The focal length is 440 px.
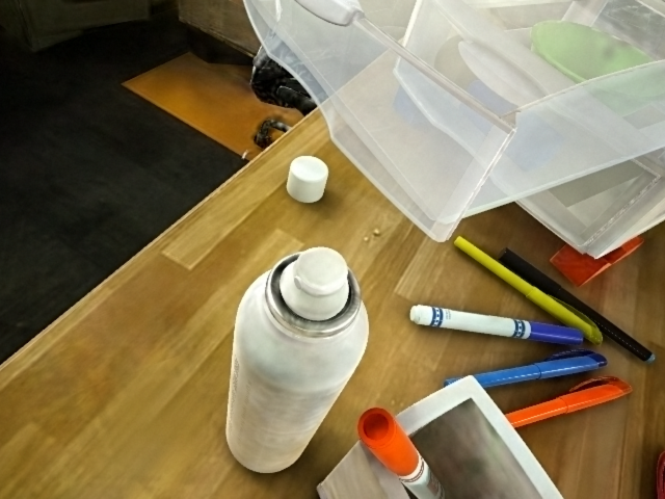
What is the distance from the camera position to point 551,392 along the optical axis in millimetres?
326

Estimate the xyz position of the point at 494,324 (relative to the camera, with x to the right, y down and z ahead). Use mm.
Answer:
(122, 57, 335)

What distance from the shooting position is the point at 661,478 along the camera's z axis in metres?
0.294

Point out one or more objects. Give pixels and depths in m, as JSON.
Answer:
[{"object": "blue marker", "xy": [516, 376], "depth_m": 0.316}, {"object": "yellow marker", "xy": [487, 262], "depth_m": 0.381}, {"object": "black marker", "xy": [619, 336], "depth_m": 0.360}, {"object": "white spray can", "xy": [320, 341], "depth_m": 0.138}]

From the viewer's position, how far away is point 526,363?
33.7 centimetres

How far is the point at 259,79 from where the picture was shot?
46.49 inches

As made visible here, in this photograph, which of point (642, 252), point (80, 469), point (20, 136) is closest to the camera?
point (80, 469)

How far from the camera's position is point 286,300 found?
0.455 feet

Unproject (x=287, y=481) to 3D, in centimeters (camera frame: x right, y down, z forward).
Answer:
(-2.6, 13.4, 25.1)

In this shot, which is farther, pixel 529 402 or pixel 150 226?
pixel 150 226

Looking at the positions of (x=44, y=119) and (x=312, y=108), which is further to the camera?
(x=44, y=119)

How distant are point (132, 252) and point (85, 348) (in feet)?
3.303

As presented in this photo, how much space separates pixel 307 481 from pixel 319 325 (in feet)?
0.532

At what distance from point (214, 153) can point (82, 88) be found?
56.4cm

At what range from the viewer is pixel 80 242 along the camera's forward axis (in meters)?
1.177

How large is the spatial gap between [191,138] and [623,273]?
4.620 feet

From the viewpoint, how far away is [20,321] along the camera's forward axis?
39.86 inches

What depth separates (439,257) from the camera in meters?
0.385
